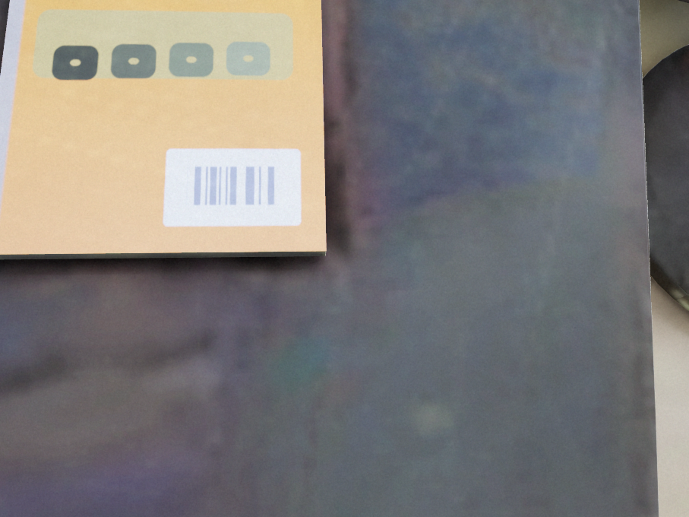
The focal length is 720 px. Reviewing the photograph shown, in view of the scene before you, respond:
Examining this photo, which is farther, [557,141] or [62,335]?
[557,141]

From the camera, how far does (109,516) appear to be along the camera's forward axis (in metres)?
0.256

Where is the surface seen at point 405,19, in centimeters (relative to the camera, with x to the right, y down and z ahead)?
(2.7, -10.7, 32.2)

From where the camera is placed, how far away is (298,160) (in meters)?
0.290

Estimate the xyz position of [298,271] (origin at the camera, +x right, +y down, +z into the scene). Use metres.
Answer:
(-0.018, 0.005, 0.286)

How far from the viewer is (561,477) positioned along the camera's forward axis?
270mm

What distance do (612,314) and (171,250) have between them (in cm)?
17.6

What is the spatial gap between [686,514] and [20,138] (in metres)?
0.647

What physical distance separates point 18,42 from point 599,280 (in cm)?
25.8

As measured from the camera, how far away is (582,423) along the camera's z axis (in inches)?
10.89

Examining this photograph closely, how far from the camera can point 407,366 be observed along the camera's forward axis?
0.278 metres

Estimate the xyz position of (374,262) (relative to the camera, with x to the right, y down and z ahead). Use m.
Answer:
(0.012, 0.002, 0.289)

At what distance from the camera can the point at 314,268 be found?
28.6 centimetres

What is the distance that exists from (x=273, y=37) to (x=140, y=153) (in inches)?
2.96

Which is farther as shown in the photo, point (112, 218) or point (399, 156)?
point (399, 156)

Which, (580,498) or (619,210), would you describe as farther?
(619,210)

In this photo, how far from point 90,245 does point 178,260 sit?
0.033 metres

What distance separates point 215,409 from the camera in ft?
0.881

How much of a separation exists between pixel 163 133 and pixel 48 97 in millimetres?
49

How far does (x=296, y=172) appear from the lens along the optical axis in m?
0.289

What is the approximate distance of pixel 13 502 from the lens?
0.255 m
